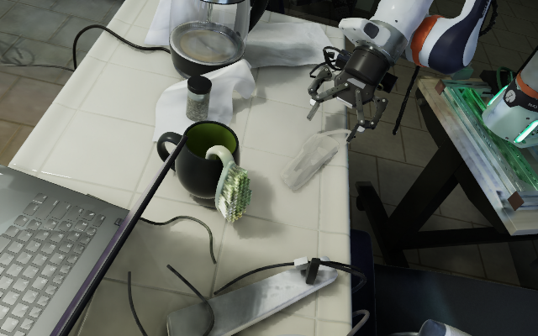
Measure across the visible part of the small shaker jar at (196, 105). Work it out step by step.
Actual size ≈ 4.0 cm
Endpoints: (186, 105), (208, 106)
Apparent size = √((208 - 186)² + (106 - 105)²) = 22 px
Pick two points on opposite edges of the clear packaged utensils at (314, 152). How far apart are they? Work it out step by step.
Actual size ≈ 5.4 cm
Endpoints: (305, 143), (324, 163)
Apparent size = √((324 - 305)² + (163 - 143)²) = 28 px
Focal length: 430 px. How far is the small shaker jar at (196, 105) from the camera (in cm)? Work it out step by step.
Distance = focal length · actual size / apparent size = 430 · 4.0 / 22 = 78.2 cm
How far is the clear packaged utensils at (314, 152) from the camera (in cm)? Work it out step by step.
Distance = focal length · actual size / apparent size = 430 · 5.4 / 28 = 82.9 cm
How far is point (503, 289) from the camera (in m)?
1.328
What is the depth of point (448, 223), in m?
2.052
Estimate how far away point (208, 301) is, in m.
0.573
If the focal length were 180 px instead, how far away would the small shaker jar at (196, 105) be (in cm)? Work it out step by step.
Distance = focal length · actual size / apparent size = 180 · 4.0 / 22 = 32.7 cm
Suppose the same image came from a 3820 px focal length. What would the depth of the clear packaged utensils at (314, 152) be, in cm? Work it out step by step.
Distance = focal length · actual size / apparent size = 3820 · 5.4 / 28 = 736.7 cm
